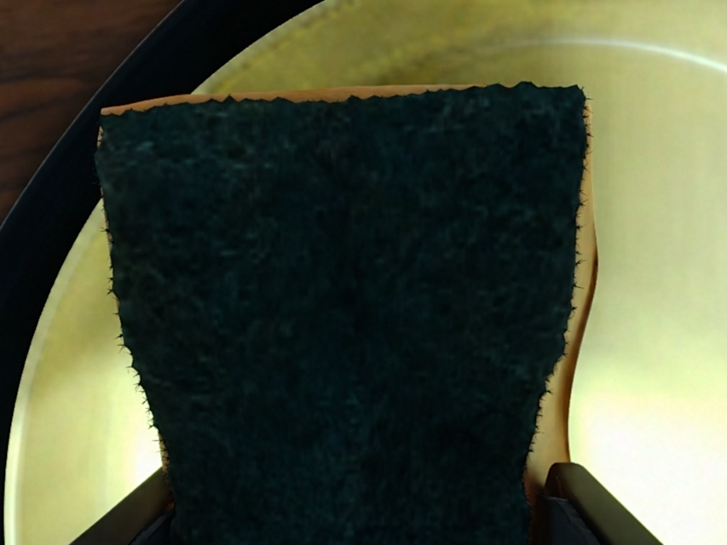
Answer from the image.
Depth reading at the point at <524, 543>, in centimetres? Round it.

That's 8 centimetres.

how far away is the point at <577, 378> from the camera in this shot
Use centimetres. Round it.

15 centimetres, roughly.

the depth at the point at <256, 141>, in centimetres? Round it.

Roughly 8 centimetres from the viewpoint.

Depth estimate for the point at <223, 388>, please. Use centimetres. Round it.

That's 8 centimetres.

